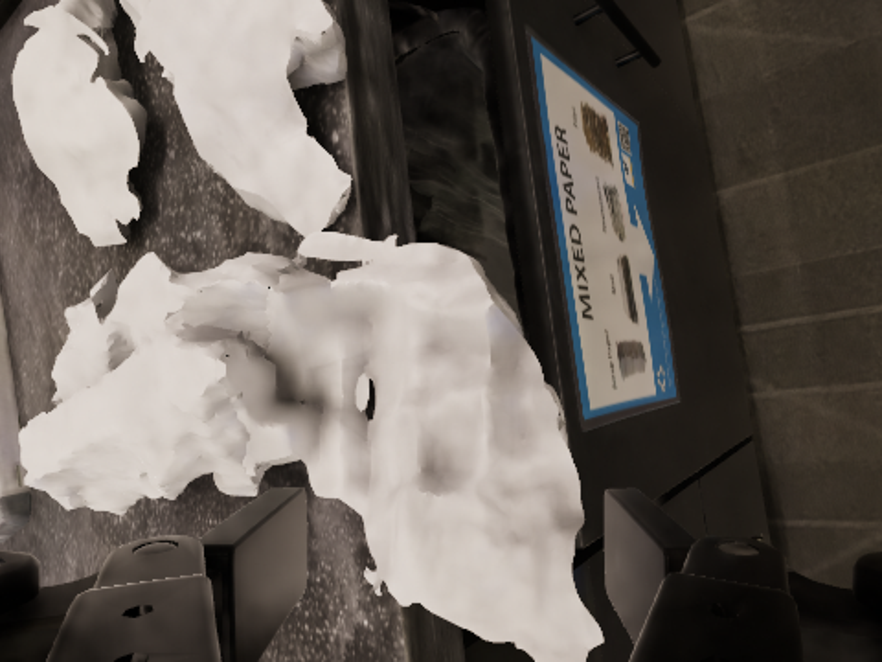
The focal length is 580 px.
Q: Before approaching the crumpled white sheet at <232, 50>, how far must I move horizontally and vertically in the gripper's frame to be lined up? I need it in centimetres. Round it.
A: left: 9 cm, up: 15 cm
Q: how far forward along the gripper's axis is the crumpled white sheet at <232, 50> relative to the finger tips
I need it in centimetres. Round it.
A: 9 cm
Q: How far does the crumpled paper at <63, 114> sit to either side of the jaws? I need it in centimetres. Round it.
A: left: 21 cm
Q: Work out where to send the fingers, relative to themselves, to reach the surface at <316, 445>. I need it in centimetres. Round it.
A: left: 6 cm, up: 0 cm, forward: 10 cm
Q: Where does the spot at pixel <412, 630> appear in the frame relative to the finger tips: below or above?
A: below
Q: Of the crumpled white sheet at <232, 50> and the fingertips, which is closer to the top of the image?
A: the crumpled white sheet at <232, 50>
